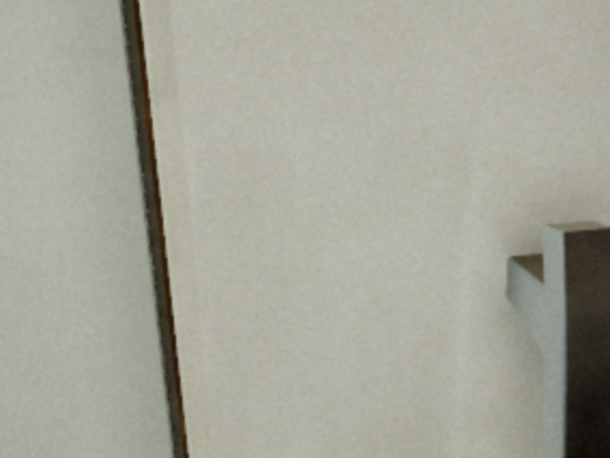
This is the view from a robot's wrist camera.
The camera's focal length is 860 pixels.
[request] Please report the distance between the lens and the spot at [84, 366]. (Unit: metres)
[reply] 0.137m
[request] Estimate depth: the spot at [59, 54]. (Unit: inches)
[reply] 4.7in
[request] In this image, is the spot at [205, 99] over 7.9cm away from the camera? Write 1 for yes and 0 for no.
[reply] 1
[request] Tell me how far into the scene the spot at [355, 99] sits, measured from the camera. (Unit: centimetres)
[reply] 12.8cm
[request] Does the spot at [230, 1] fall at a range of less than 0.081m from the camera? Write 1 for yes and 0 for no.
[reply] 0
